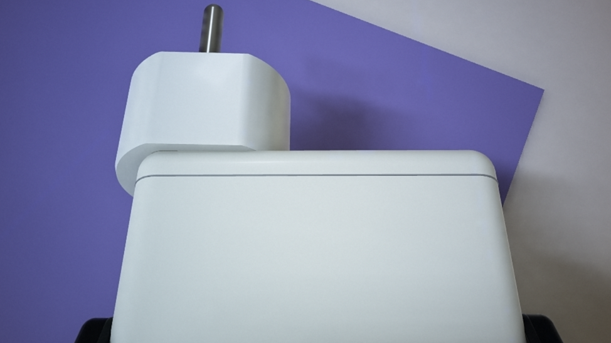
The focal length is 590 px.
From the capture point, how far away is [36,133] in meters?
0.203

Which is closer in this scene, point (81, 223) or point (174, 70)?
point (174, 70)

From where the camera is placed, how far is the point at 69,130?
0.203 m

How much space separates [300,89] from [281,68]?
1.0 cm

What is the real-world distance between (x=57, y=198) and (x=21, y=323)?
0.041 meters

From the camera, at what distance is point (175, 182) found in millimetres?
109

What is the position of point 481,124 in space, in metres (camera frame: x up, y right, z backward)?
(0.016, 0.060, -0.200)

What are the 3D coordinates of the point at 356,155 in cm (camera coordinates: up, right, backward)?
(0.3, 1.0, -11.2)

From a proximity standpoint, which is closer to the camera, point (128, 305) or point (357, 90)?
point (128, 305)

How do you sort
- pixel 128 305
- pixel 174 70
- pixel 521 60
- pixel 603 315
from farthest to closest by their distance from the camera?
pixel 521 60, pixel 603 315, pixel 174 70, pixel 128 305

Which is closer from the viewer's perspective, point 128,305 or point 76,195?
point 128,305

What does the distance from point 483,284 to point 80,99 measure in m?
0.159

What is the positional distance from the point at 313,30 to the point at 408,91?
4.1 centimetres

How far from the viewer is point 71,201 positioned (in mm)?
196

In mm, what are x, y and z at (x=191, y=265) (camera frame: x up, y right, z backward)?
(-16, -20, -101)

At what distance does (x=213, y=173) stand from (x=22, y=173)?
0.389 ft

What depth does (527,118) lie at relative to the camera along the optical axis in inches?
7.89

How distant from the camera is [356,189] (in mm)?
108

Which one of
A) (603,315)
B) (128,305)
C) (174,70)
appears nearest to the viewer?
(128,305)

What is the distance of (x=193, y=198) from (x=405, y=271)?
0.040 m

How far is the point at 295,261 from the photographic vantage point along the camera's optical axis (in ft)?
0.332

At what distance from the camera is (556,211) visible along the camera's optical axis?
19.4 centimetres

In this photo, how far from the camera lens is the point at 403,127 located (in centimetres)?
20.1
